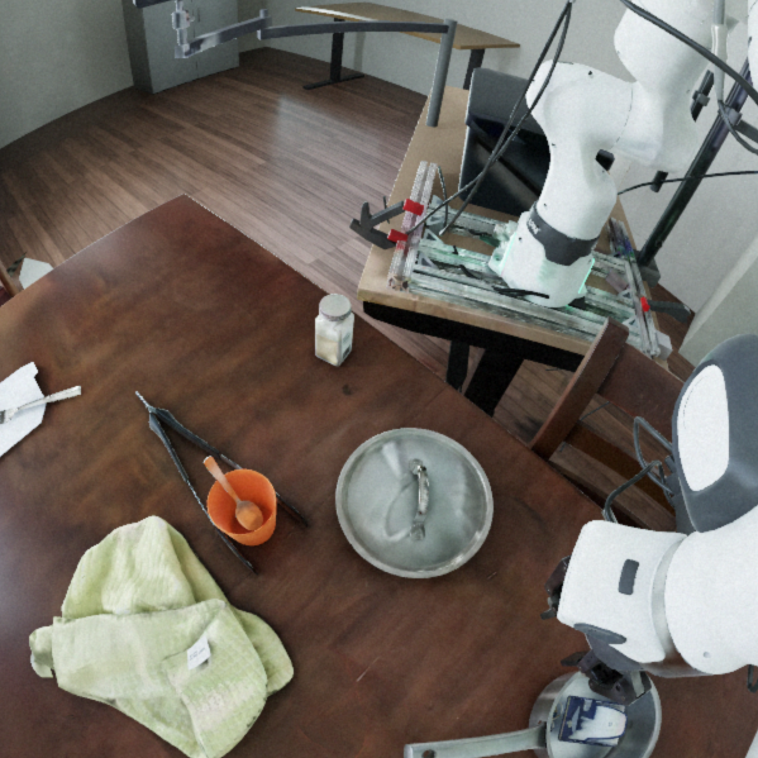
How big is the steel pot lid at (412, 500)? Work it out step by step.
Real size ≈ 19.4 cm
Endpoints: (358, 446), (470, 559)
Apparent size = sqrt((470 - 358)^2 + (559 - 446)^2) = 159 px
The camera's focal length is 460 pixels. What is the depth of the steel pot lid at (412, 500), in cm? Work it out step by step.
Distance = focal length * real size / apparent size = 460 * 19.4 / 159 = 56.1 cm
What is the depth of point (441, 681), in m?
0.476
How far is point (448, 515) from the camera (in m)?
0.539
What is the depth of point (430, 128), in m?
1.100
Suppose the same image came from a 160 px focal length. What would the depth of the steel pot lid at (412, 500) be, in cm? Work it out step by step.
Distance = focal length * real size / apparent size = 160 * 19.4 / 159 = 19.5 cm
